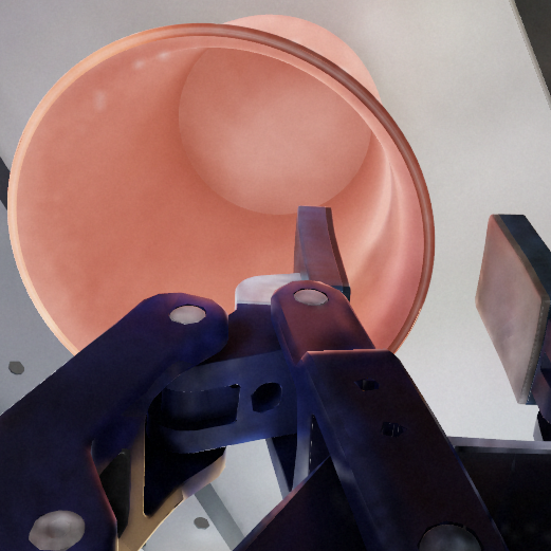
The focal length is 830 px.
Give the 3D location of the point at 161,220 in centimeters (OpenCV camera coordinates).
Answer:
(-2.9, -1.4, 20.9)

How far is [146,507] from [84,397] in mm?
23

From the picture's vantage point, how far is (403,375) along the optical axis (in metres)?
0.100

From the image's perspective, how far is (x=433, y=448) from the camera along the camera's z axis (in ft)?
0.288

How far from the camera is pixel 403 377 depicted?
0.099 metres

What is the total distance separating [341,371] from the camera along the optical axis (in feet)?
0.326

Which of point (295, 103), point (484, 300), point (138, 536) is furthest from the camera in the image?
point (295, 103)

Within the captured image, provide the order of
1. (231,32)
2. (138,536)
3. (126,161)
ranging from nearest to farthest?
1. (138,536)
2. (231,32)
3. (126,161)

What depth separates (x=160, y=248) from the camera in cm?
20.2

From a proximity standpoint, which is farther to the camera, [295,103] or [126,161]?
[295,103]

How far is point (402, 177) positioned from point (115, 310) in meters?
0.070

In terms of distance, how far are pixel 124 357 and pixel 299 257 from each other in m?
0.051

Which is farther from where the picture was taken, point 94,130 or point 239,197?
point 239,197

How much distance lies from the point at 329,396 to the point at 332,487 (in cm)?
1.0

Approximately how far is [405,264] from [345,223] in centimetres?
5.9

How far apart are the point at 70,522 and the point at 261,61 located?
0.515ft

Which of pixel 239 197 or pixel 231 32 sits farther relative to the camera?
pixel 239 197

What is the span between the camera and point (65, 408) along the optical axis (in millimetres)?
99

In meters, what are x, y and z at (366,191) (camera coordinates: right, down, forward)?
(0.023, -0.021, 0.211)

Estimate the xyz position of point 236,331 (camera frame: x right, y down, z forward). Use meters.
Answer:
(-0.006, 0.008, 0.126)

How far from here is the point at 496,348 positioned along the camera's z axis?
161 millimetres

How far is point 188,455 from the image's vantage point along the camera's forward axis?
12.6cm

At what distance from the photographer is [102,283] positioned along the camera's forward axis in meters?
0.179
